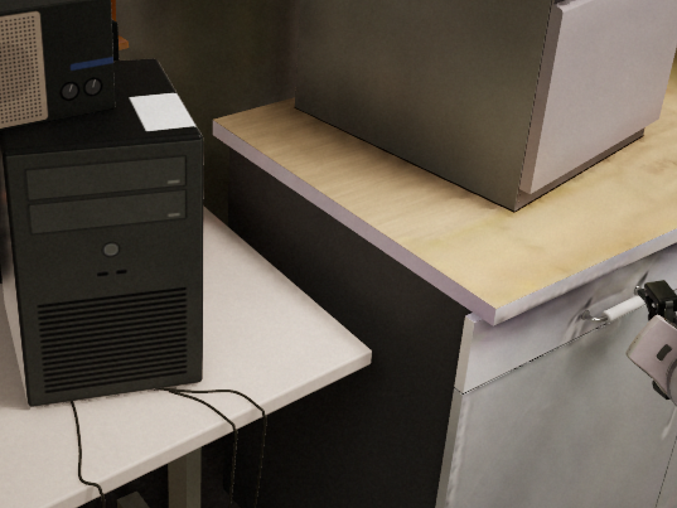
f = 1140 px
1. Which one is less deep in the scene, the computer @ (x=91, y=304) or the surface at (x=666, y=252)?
computer @ (x=91, y=304)
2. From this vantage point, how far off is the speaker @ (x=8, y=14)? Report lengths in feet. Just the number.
4.1
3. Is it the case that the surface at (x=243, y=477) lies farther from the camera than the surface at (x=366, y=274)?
yes
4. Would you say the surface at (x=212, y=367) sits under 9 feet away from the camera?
yes
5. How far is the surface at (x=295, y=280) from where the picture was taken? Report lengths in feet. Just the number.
6.0
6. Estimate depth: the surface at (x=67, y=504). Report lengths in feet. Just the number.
4.5
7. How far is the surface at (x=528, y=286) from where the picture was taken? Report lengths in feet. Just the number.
4.9
